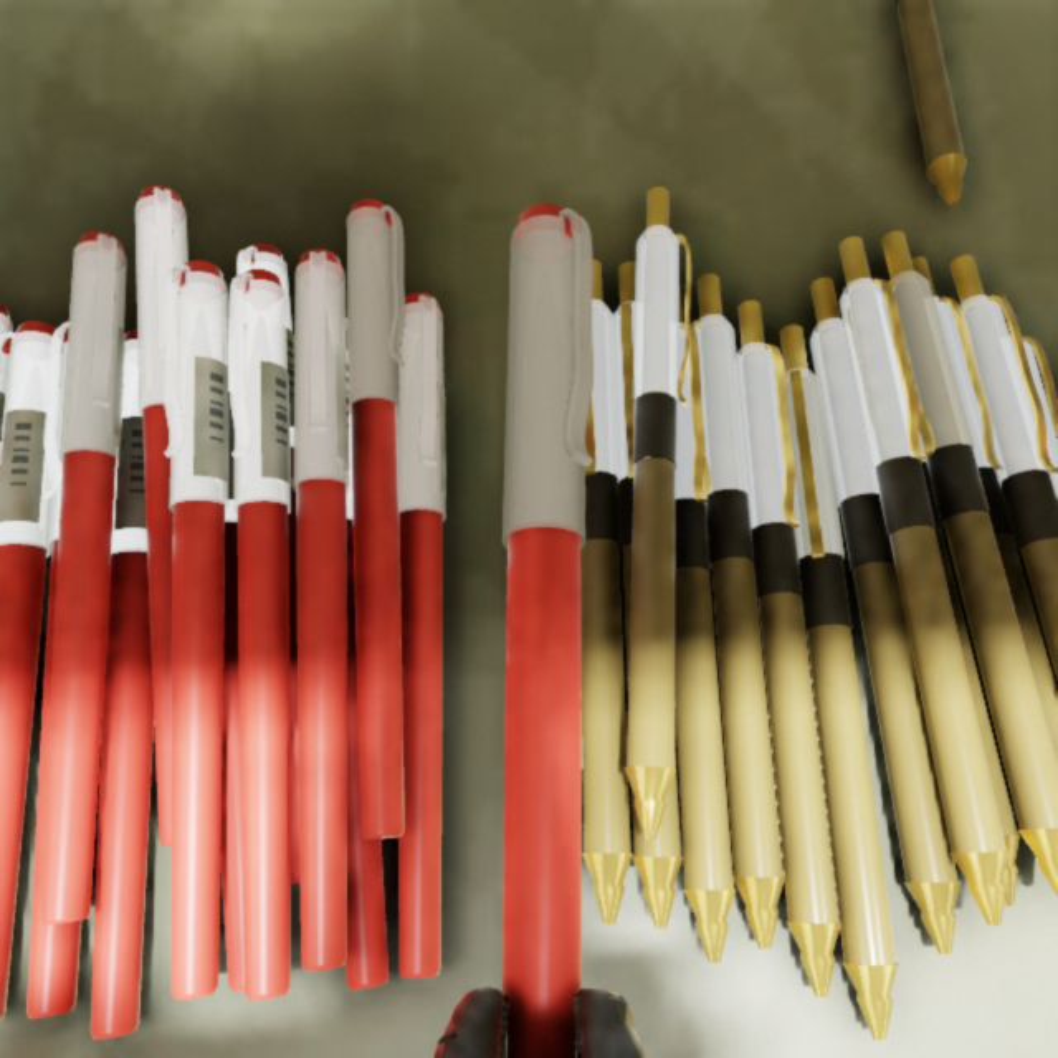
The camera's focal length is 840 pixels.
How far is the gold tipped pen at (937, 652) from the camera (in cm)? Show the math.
Real size ≈ 14.4 cm
Edges: (855, 236), (992, 925)
Size in pixels = √((992 − 855)² + (925 − 236)²) = 702 px
Depth = focal length × real size / size in pixels = 840 × 14.4 / 702 = 17.2 cm
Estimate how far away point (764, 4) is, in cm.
24.4
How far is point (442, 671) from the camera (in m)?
0.17
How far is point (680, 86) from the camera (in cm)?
23.2
